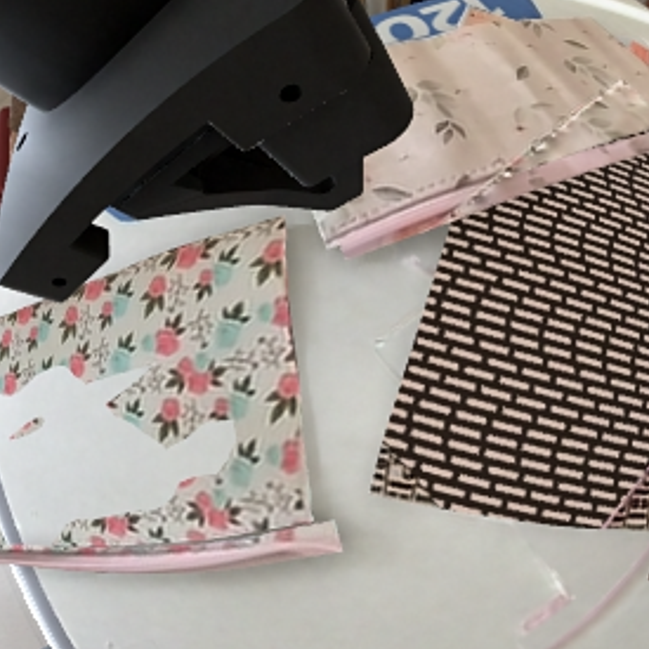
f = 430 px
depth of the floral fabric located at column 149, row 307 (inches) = 7
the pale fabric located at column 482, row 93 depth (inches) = 7
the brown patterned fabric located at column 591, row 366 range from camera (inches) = 5
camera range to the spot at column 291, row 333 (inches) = 6
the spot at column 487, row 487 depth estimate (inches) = 5
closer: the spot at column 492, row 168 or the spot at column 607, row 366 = spot at column 607, row 366
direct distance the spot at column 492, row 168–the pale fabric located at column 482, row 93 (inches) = 2
